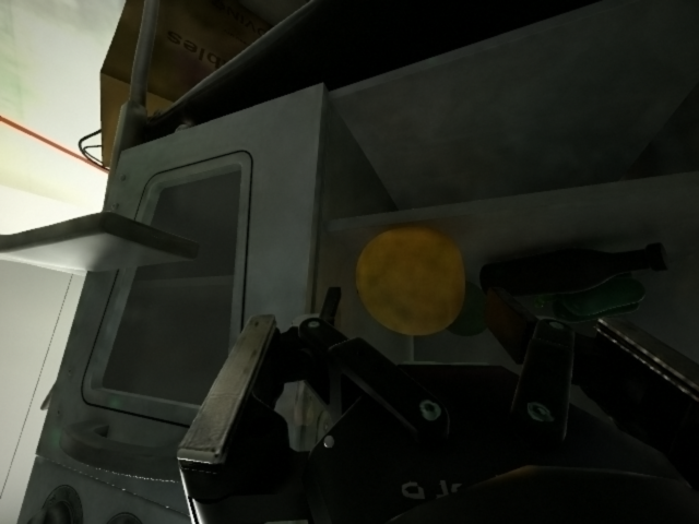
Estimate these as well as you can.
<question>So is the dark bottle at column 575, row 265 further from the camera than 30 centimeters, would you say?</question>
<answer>nope</answer>
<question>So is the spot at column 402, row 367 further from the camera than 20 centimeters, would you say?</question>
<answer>nope</answer>
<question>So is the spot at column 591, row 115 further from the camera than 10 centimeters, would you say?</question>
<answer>yep</answer>
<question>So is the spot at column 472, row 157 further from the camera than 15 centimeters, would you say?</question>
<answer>yep</answer>
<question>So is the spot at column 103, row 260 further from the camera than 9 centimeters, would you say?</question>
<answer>yep</answer>
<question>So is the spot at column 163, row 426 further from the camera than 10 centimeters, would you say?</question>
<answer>yep</answer>
